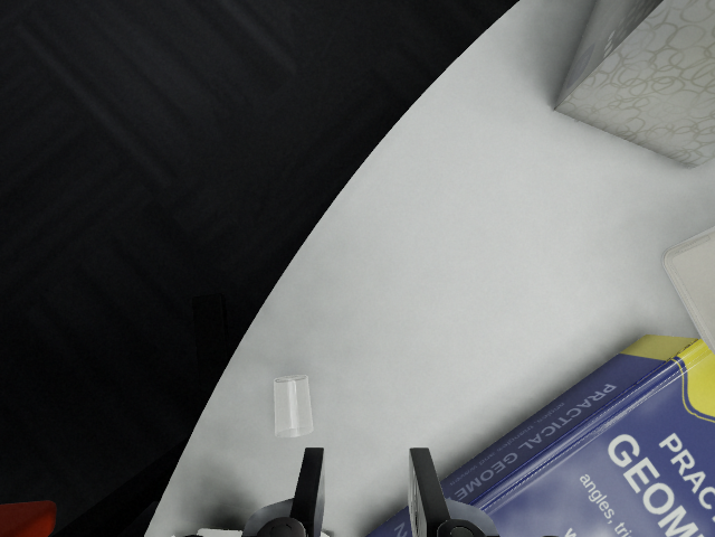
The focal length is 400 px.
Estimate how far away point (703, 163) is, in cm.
28.4
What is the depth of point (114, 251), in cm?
100.2
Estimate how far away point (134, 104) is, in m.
1.047
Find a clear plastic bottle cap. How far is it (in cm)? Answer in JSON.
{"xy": [287, 402], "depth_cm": 24.7}
